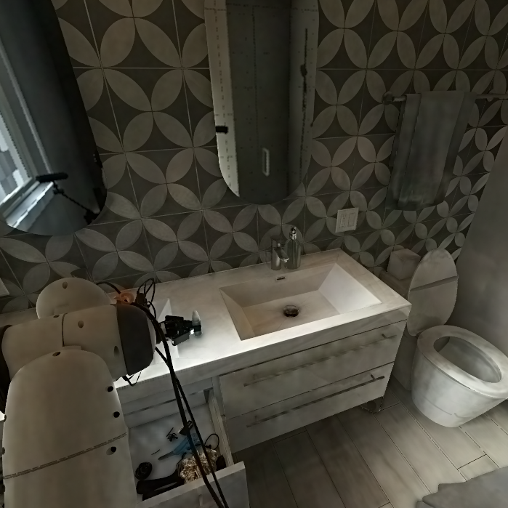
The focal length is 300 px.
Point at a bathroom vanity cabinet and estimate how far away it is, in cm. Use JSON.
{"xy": [262, 418], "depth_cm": 114.7}
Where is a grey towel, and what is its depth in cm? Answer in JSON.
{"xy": [434, 123], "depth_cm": 123.1}
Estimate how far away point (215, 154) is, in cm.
107.1
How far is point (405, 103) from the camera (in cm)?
117.6
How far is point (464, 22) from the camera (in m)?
1.149
